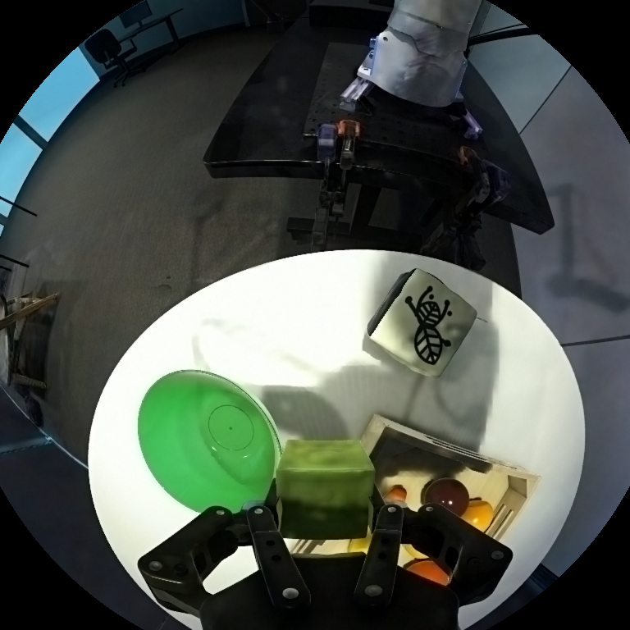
Which of the two, the light green cube at (344, 485) or point (525, 149), is further from the camera?
point (525, 149)
Let me know the depth of point (358, 393). Answer in millimetres. Digits only.
269
Identify whichever of point (242, 238) and point (521, 312) lies farther from the camera.
point (242, 238)
Quick one: depth of point (427, 134) in millimetres? Digits only.
279
